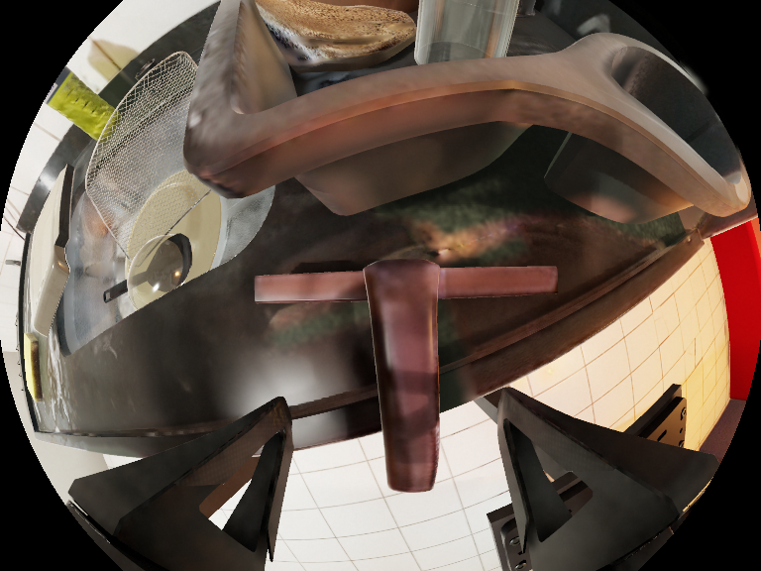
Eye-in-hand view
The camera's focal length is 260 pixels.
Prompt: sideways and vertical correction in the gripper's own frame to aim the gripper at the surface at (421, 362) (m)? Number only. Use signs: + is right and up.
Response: (0.012, 0.011)

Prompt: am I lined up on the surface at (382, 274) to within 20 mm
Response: no

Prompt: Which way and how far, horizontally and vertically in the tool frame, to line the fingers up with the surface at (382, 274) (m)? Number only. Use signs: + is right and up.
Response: (-0.004, 0.043)

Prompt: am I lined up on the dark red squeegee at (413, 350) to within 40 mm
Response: yes

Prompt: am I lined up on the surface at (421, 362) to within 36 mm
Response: yes

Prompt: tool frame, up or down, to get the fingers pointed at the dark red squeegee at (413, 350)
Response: up

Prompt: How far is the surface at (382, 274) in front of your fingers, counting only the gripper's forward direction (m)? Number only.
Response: 0.032

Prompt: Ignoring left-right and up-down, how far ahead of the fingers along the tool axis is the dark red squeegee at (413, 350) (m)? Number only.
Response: 0.019

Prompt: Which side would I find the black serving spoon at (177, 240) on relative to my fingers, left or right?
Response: left

